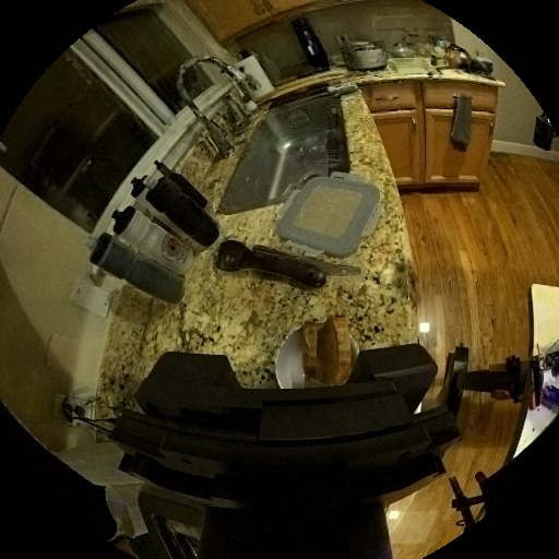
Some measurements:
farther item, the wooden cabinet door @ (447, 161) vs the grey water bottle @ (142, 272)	the wooden cabinet door
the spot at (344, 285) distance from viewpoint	12.8in
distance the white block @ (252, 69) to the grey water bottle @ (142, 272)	47.8in
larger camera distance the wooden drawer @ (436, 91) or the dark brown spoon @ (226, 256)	the wooden drawer
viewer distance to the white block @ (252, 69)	30.7in
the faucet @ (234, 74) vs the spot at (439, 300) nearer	the faucet @ (234, 74)
